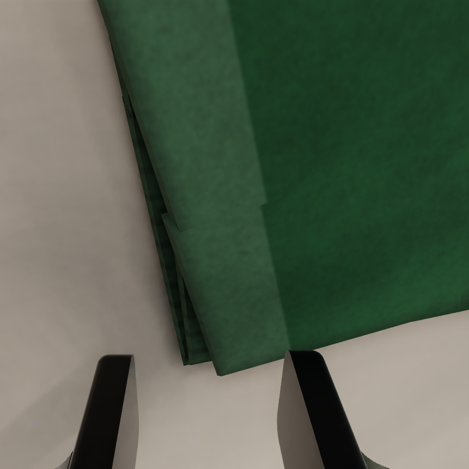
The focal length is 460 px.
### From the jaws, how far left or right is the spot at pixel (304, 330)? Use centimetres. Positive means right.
3.1

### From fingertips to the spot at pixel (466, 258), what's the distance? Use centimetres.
9.4

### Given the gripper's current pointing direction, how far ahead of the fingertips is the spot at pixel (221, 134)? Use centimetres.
3.9

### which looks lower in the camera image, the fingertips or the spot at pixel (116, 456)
the spot at pixel (116, 456)

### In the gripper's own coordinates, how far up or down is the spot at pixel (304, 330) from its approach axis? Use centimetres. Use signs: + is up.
-1.9

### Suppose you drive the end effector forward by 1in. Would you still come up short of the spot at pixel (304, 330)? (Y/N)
Y

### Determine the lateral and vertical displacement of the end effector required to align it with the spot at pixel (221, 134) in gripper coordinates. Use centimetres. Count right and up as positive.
0.3, 4.1

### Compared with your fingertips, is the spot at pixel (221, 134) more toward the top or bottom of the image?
top

